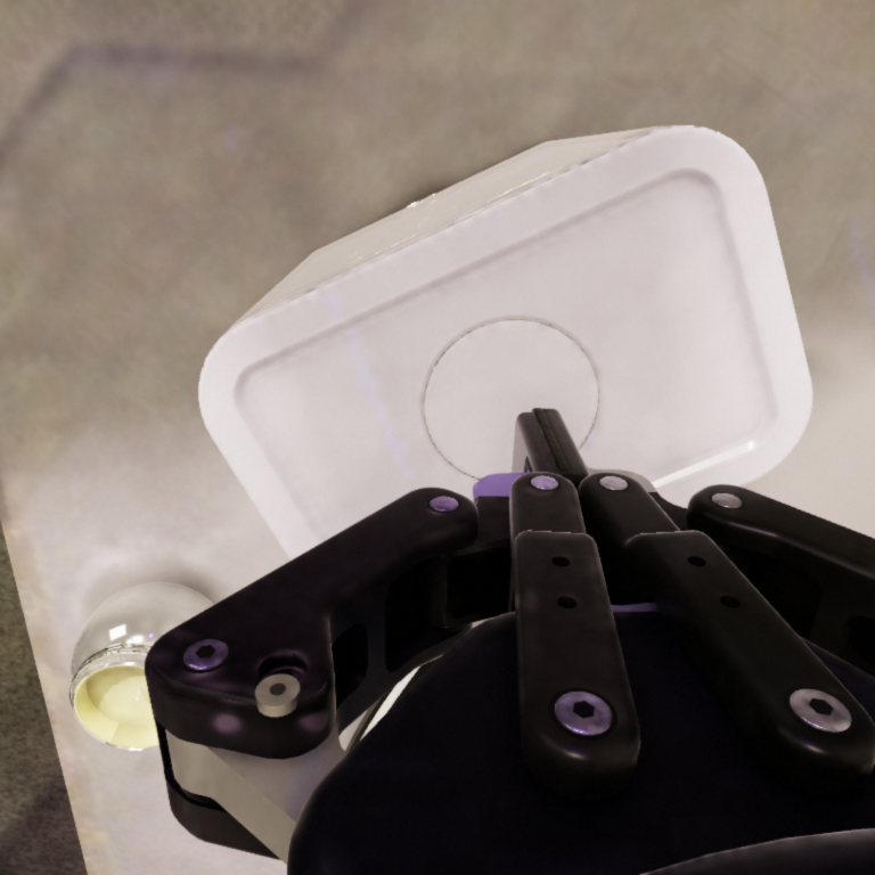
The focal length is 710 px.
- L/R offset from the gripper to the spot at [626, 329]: right by 2.9 centimeters
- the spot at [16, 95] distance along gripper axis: 19.0 centimeters
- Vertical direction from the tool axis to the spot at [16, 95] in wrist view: up
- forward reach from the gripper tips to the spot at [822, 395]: 19.3 centimeters
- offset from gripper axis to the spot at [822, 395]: right by 19.0 centimeters, then down by 6.5 centimeters
